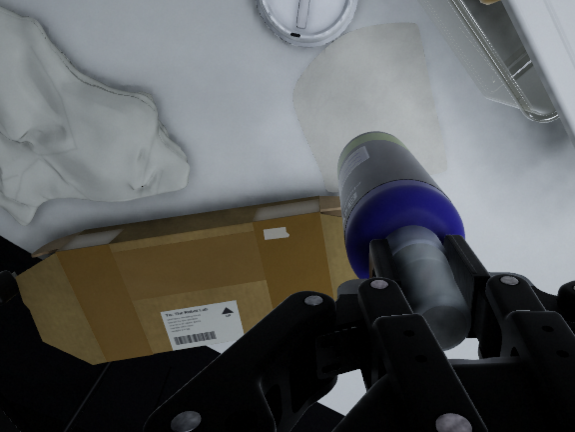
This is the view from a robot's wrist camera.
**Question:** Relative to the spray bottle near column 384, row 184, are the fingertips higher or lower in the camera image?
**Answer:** lower

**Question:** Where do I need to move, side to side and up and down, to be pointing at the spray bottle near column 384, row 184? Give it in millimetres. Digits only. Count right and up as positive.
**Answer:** (-9, +23)

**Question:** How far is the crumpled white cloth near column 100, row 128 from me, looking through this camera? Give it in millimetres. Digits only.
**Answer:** 399

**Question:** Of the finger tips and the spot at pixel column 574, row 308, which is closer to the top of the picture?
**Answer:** the finger tips

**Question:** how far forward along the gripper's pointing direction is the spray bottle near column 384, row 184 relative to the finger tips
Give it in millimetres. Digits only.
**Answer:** 24

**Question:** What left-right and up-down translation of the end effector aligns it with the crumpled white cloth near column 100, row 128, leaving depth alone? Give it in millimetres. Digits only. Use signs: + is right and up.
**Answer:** (-227, +8)

